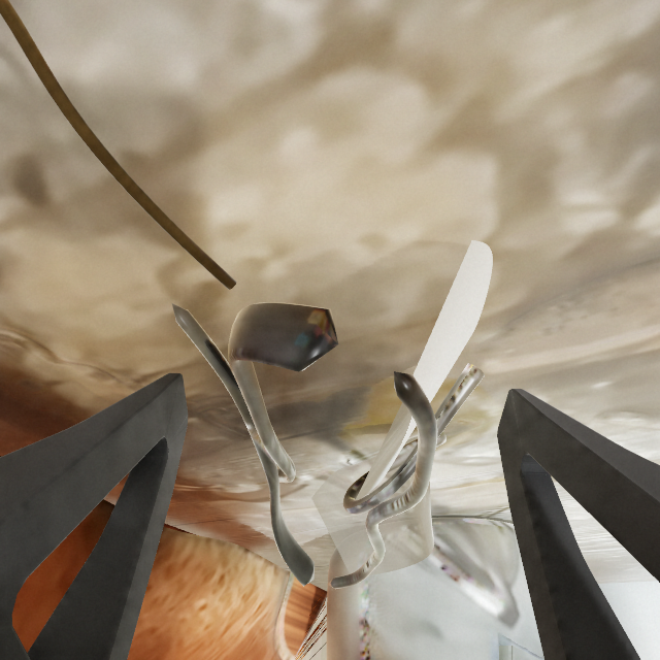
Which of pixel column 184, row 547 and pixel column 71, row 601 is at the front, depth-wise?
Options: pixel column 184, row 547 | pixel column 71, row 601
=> pixel column 71, row 601
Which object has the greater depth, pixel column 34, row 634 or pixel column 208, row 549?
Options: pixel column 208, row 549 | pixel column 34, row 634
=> pixel column 208, row 549
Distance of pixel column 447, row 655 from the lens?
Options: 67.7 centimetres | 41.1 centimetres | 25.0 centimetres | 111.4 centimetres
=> 25.0 centimetres
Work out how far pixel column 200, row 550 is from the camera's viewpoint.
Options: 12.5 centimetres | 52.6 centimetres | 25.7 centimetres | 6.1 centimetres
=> 25.7 centimetres
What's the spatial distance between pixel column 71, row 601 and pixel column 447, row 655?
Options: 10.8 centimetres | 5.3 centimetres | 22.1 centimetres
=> 22.1 centimetres
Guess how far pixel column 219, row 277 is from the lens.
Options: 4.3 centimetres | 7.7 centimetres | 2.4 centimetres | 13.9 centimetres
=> 7.7 centimetres
